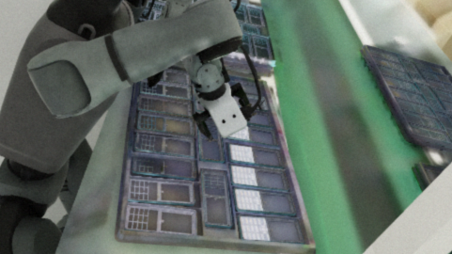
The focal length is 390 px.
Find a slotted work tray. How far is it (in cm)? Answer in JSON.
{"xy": [229, 238], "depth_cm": 70.3}
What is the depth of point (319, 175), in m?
0.933
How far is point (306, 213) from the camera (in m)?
0.801
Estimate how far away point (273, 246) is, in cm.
72.1
